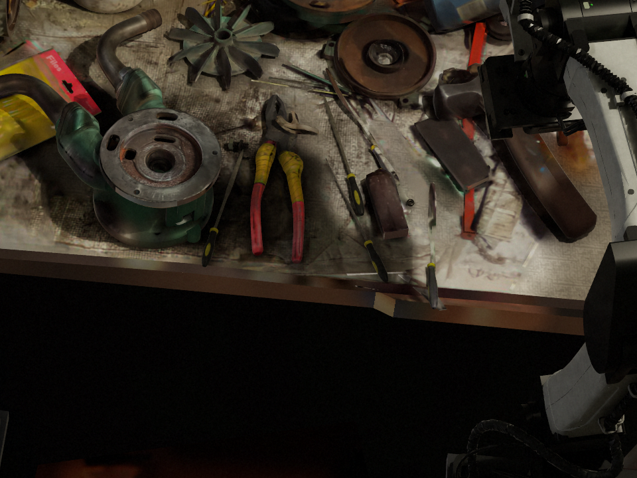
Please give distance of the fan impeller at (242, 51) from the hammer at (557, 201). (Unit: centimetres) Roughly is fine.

37

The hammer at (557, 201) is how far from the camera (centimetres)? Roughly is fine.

231

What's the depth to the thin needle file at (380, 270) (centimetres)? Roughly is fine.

227

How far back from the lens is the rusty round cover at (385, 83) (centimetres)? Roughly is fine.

242

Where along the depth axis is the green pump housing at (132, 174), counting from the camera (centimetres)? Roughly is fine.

224

